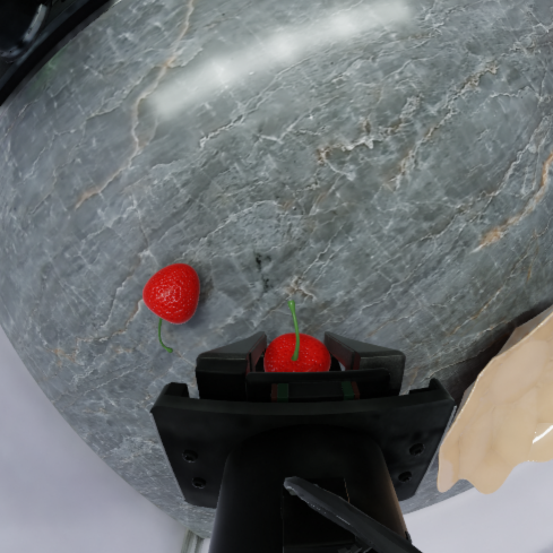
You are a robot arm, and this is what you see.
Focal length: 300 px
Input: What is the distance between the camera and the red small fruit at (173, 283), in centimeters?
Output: 18.1 centimeters
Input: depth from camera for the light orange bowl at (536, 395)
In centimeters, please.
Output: 22.4 centimeters
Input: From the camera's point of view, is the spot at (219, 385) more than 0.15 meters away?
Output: no
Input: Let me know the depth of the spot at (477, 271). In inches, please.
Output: 7.6 inches
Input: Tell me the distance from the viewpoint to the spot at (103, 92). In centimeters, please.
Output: 16.6 centimeters
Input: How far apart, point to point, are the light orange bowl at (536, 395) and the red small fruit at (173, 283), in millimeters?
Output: 386 millimeters
